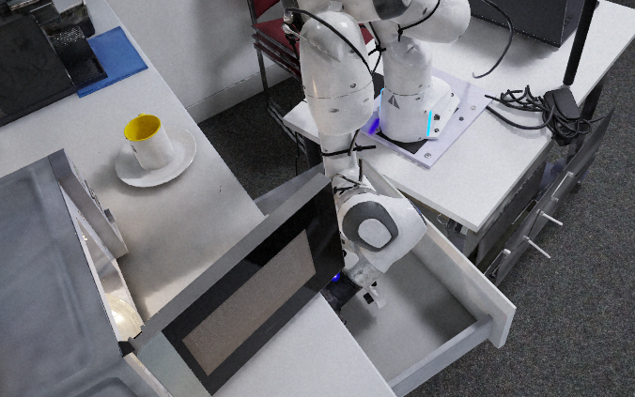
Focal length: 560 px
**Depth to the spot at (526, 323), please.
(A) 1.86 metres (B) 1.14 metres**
(A)

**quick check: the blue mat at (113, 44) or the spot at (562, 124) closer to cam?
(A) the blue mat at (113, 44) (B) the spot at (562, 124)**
(B)

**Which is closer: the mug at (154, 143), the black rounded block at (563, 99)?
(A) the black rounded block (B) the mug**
(B)

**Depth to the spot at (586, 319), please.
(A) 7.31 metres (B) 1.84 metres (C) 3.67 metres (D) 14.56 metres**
(B)

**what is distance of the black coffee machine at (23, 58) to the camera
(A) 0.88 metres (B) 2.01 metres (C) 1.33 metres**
(C)

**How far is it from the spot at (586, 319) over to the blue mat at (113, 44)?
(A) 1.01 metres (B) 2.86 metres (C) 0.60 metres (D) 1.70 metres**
(D)

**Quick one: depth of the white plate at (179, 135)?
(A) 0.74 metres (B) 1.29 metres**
(B)

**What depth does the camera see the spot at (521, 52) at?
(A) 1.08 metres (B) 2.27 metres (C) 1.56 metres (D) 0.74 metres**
(C)

